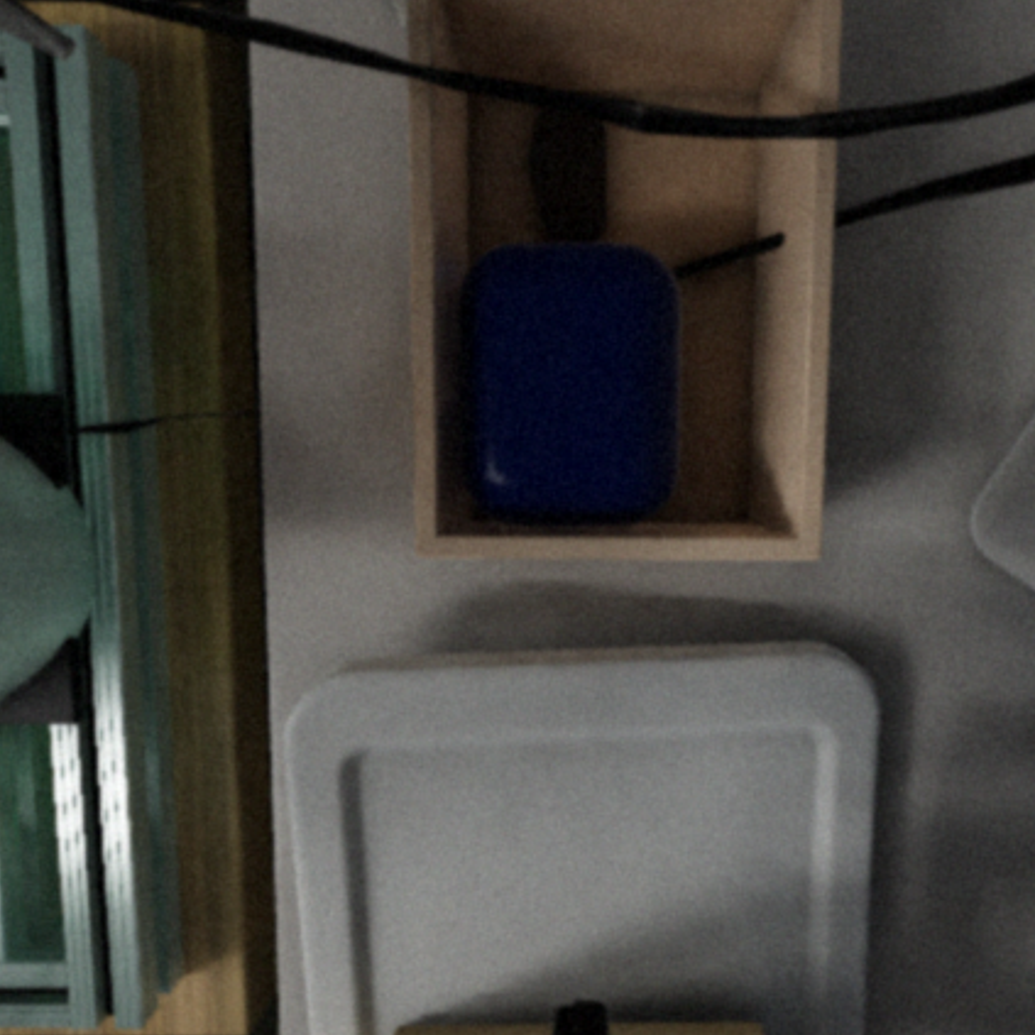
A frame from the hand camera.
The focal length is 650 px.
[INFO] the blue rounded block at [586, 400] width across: 0.066 metres.
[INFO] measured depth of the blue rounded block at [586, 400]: 0.186 metres.
